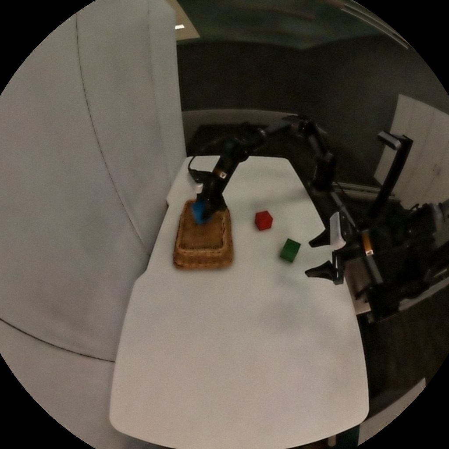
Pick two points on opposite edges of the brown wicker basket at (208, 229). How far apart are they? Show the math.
True size ≈ 19.3 cm
Edge pixels: (176, 234), (231, 234)
Size in pixels = 231 - 176 = 55 px
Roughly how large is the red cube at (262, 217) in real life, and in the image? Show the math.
True size ≈ 6.9 cm
Edge pixels: (261, 211), (266, 229)
Size in pixels = √((266 - 261)² + (229 - 211)²) = 19 px
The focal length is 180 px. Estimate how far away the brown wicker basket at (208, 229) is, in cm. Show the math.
Distance from the camera = focal length · true size / size in pixels = 180 · 19.3 / 55 = 63.2 cm
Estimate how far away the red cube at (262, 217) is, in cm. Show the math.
Distance from the camera = focal length · true size / size in pixels = 180 · 6.9 / 19 = 65.4 cm
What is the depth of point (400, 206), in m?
0.726
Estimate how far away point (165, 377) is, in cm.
30.9
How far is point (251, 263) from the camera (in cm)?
55.6
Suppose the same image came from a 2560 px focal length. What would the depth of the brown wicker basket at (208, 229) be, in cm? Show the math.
Distance from the camera = focal length · true size / size in pixels = 2560 · 19.3 / 55 = 898.3 cm
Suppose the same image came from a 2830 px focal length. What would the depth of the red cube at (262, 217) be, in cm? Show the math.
Distance from the camera = focal length · true size / size in pixels = 2830 · 6.9 / 19 = 1027.7 cm
